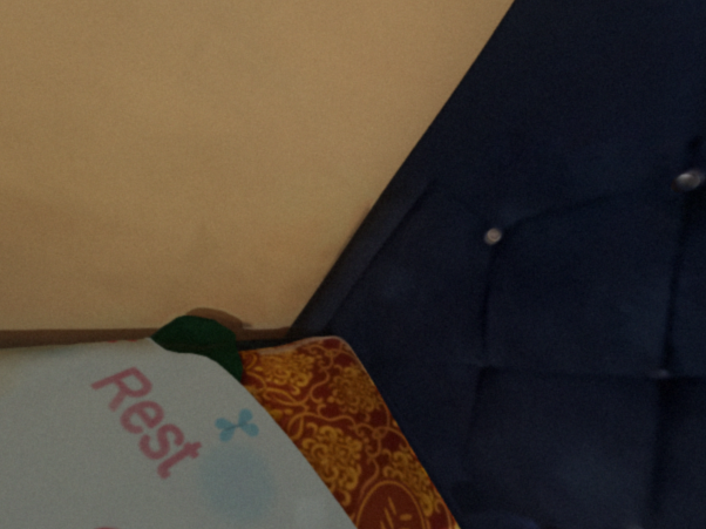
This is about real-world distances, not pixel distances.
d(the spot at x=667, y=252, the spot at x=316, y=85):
0.59 m
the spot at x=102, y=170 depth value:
0.51 m
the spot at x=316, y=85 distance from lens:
0.58 m
